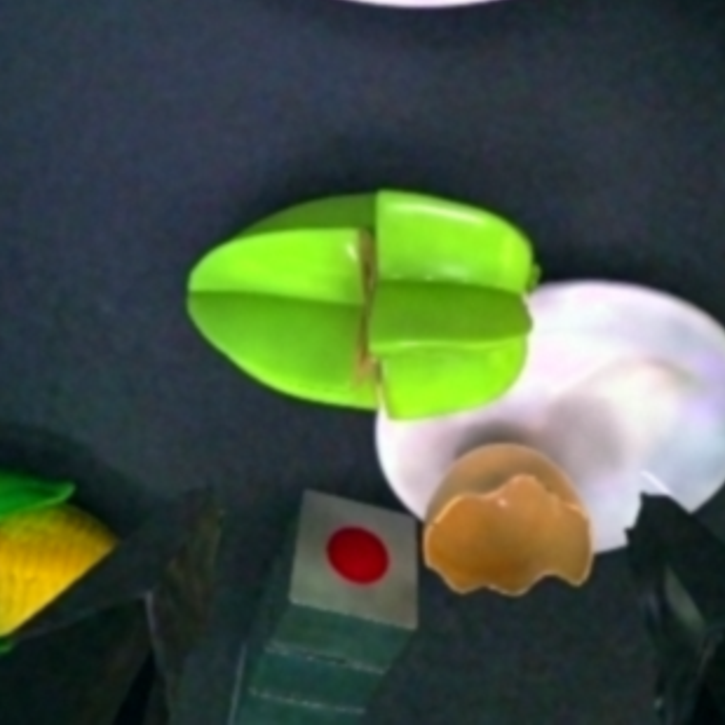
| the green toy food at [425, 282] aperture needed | 3.0 cm |
